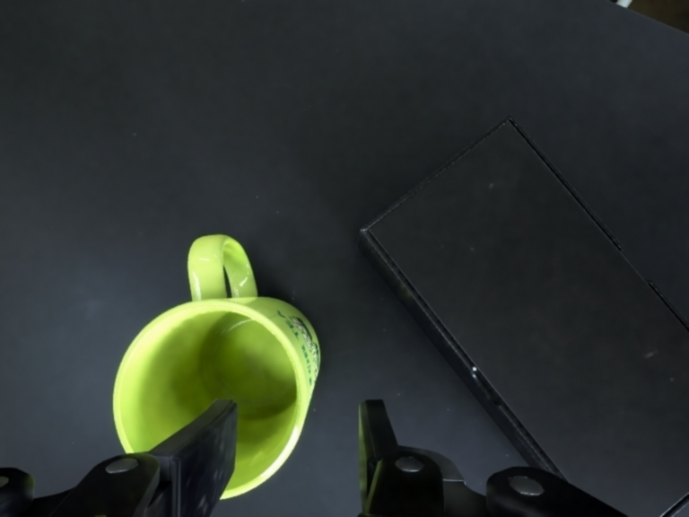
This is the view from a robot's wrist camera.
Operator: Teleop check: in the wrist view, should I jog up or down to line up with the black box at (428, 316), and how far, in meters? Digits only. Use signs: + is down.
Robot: -0.030
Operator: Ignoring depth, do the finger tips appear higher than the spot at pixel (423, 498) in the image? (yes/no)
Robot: Yes.
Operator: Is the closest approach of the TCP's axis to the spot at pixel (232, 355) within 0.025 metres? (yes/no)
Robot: No.
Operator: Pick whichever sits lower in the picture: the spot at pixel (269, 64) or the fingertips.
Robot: The fingertips.
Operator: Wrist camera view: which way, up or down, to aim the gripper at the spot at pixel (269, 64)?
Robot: up
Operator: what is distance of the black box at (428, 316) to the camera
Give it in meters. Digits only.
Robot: 0.179
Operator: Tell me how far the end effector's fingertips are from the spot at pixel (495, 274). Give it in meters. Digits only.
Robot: 0.123
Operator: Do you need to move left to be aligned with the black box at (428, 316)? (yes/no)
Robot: No.
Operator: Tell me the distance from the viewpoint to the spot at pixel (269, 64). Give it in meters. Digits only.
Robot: 0.270
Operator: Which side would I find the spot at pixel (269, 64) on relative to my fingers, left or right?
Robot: left
